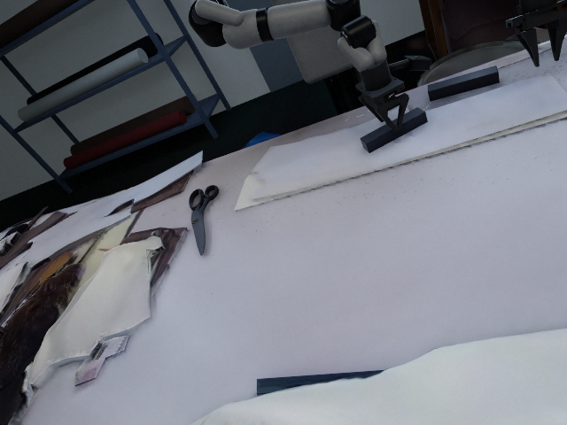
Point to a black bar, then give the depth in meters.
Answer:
(379, 140), 0.838 meters

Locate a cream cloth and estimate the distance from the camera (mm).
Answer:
[112,287], 823 mm

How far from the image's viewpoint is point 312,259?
68.8 cm

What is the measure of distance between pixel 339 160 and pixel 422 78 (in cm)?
109.7

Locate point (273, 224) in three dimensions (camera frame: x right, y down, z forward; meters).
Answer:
(-0.022, 0.025, 0.817)

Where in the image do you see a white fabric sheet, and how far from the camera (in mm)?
(469, 117), 789 mm

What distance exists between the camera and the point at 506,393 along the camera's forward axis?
0.376 metres

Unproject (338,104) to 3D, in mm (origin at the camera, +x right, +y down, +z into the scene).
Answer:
(183, -359, 1280)

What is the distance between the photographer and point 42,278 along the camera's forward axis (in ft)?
3.480

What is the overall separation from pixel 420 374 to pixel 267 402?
0.183 meters

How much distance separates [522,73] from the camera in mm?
835

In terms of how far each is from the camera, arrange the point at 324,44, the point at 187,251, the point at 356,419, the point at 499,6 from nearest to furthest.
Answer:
1. the point at 356,419
2. the point at 187,251
3. the point at 324,44
4. the point at 499,6

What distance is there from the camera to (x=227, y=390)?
0.564 meters

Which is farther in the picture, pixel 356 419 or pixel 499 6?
pixel 499 6

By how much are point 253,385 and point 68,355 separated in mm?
429

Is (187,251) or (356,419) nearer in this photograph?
(356,419)

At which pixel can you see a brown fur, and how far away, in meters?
(37, 323), 0.851 meters

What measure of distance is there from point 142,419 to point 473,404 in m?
0.472

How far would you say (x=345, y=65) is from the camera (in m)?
1.084

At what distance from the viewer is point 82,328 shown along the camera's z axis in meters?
0.780

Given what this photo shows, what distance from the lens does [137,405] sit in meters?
0.614

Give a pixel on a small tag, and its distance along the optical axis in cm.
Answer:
(94, 367), 71.7 cm
